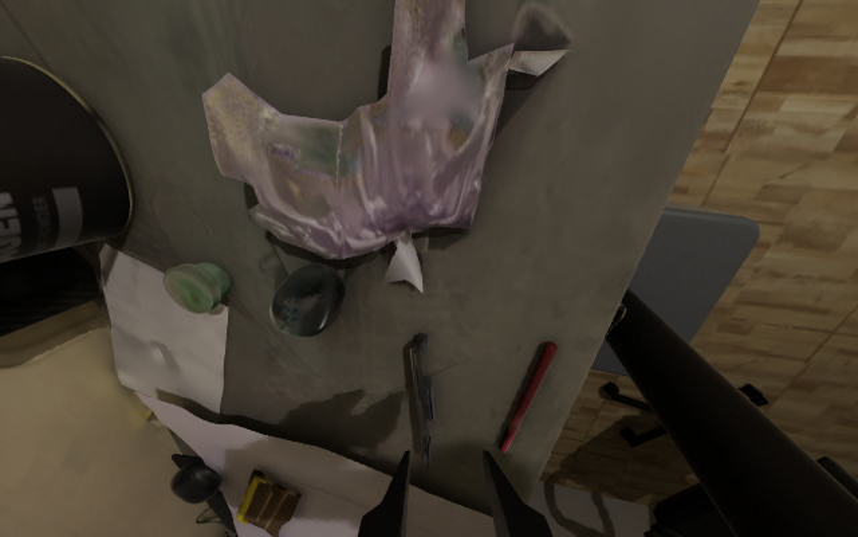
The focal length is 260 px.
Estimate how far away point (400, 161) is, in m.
0.132
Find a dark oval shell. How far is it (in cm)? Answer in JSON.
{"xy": [298, 317], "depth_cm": 17.8}
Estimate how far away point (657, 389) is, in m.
0.473
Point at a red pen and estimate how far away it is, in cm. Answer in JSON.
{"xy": [535, 381], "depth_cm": 20.4}
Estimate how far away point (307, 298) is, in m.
0.175
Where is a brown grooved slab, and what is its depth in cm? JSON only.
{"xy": [270, 497], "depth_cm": 36.7}
